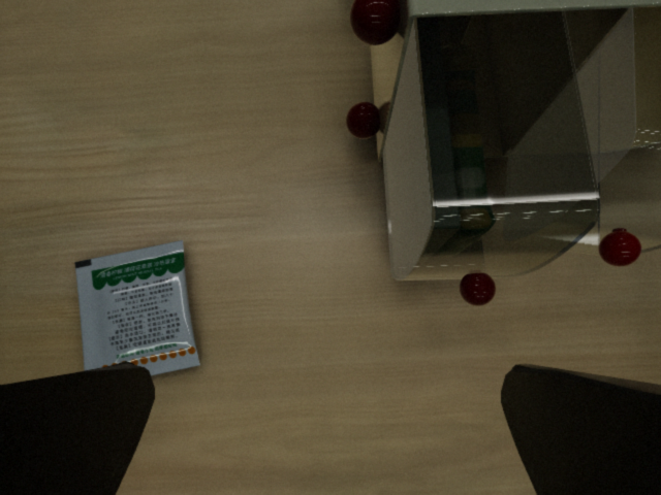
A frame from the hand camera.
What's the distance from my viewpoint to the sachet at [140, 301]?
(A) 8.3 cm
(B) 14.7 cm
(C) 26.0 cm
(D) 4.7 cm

(C) 26.0 cm

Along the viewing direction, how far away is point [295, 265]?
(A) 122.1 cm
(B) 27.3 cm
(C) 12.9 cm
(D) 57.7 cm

(B) 27.3 cm

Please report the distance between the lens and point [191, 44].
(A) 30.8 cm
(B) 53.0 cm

(A) 30.8 cm

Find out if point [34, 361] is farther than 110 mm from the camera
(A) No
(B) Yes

(B) Yes

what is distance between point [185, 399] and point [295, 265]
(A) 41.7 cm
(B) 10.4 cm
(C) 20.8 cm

(B) 10.4 cm

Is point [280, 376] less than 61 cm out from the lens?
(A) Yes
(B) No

(A) Yes

